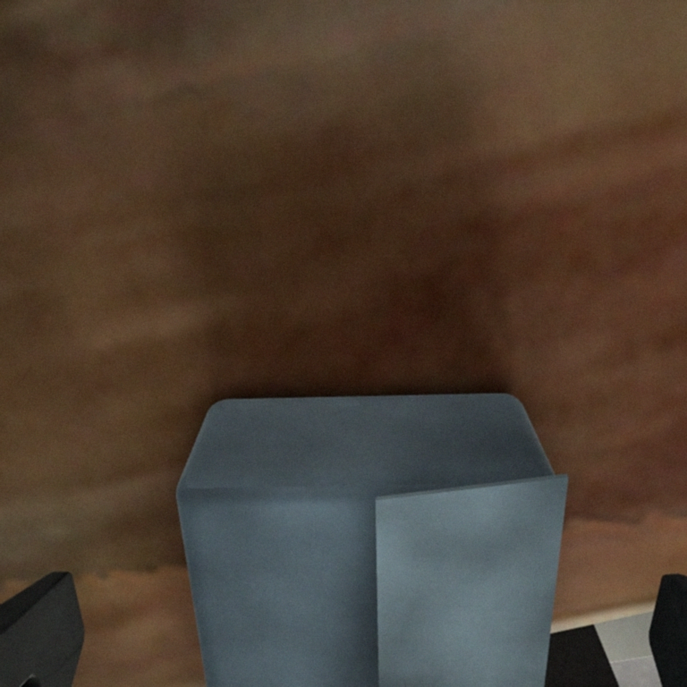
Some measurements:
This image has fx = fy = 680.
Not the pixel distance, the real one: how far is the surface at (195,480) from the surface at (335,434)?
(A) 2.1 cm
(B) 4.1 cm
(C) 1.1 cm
(A)
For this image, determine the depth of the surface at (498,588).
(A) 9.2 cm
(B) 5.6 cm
(A)
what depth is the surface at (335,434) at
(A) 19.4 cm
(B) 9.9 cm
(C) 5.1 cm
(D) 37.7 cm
(B)
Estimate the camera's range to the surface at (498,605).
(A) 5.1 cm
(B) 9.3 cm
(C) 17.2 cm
(B)
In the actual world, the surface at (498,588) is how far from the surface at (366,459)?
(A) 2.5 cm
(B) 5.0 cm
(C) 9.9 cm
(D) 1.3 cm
(A)
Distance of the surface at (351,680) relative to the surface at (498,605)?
2.6 cm.
